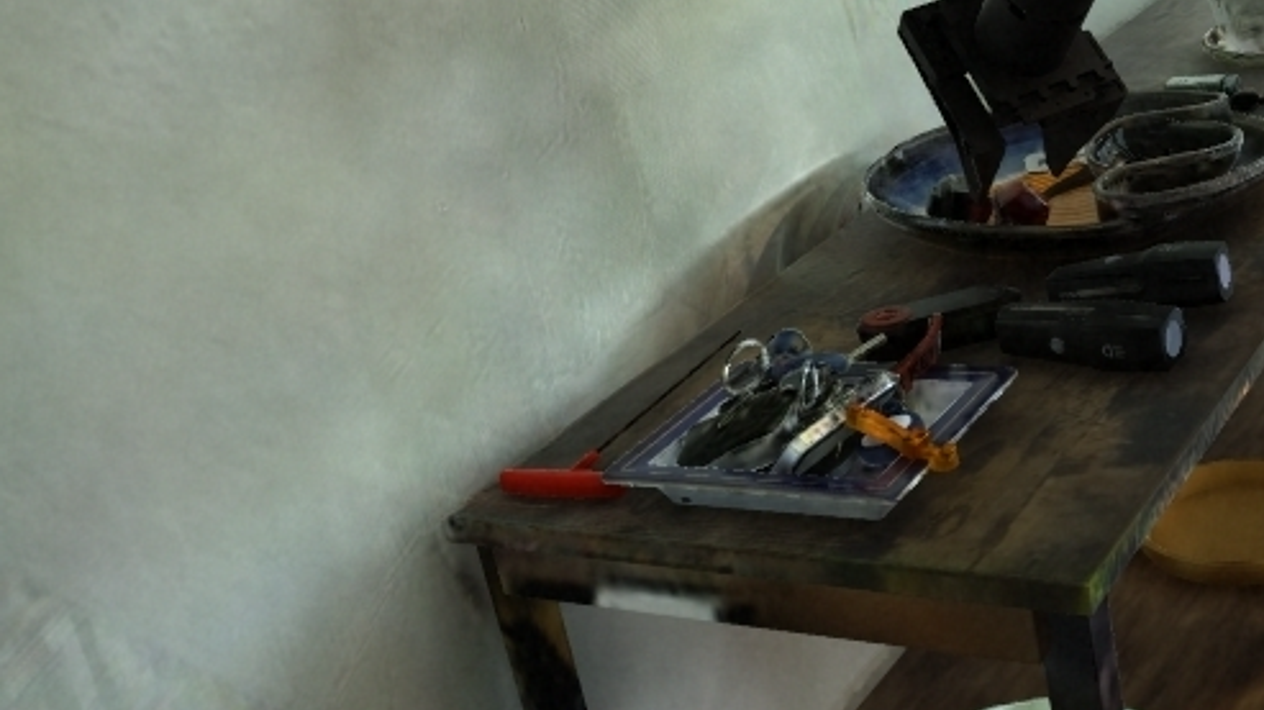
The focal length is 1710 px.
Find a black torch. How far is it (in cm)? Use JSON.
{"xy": [1144, 324], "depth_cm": 87.9}
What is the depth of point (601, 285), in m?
1.018
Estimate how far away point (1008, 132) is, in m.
1.265
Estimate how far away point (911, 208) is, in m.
1.170
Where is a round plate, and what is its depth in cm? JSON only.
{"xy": [1160, 116], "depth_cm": 115.8}
